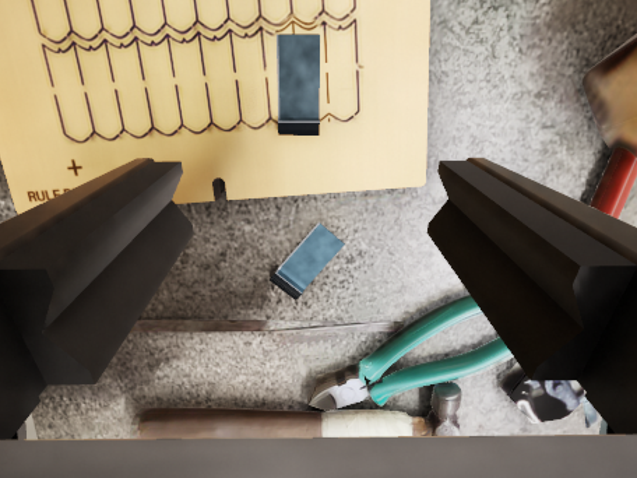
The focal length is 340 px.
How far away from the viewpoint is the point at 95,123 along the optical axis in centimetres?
19.4

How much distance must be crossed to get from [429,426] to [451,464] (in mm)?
276

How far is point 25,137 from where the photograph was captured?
7.63 inches

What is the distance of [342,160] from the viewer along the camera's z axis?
0.205 meters

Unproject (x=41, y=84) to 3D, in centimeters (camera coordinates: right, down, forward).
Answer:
(-15.5, -8.6, 18.7)

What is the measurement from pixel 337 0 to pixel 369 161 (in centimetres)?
8.6

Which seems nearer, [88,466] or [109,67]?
[88,466]

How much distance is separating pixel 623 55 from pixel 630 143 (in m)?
0.055

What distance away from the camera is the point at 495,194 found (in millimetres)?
69

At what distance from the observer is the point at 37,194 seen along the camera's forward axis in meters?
0.202

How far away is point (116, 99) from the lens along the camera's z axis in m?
0.191

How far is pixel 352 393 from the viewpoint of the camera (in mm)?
252

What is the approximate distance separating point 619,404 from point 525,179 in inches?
1.77

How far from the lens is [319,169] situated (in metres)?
0.205

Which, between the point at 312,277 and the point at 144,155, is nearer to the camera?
the point at 144,155

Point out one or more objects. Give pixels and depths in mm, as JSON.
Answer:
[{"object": "thin file", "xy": [238, 327], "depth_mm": 247}, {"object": "green handled pliers", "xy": [337, 396], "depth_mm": 252}]

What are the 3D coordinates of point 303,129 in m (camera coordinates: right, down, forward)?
(-0.009, -0.063, 0.195)

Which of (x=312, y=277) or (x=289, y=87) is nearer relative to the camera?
(x=289, y=87)
